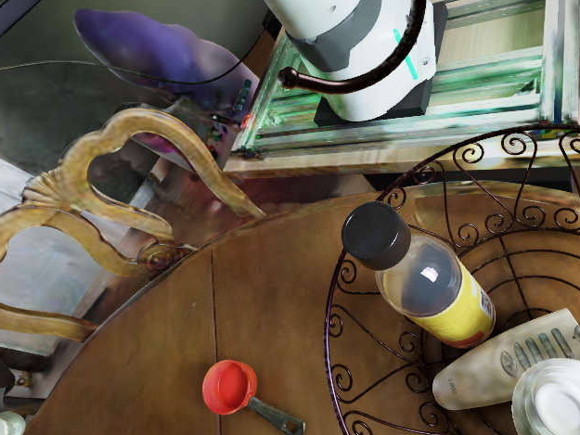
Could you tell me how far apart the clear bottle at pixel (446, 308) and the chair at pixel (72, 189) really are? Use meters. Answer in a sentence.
The clear bottle at pixel (446, 308) and the chair at pixel (72, 189) sit about 0.647 m from each other.
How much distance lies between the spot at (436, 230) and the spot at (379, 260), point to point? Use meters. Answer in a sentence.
The vector from the spot at (436, 230) to the spot at (379, 260) has a length of 0.245 m.
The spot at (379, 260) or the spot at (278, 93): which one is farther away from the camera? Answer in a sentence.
In terms of distance to the camera, between the spot at (379, 260) and the spot at (278, 93) the larger belongs to the spot at (278, 93).
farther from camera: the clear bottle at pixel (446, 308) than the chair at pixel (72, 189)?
No
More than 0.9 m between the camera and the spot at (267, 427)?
No
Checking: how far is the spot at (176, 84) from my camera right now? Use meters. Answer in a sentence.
From the look of it, the spot at (176, 84) is 1.263 m from the camera.
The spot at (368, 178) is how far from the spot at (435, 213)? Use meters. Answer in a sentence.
The spot at (368, 178) lies at a distance from the spot at (435, 213) of about 0.209 m.
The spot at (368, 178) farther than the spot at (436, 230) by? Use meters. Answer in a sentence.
From the viewpoint, the spot at (368, 178) is farther than the spot at (436, 230) by approximately 0.207 m.
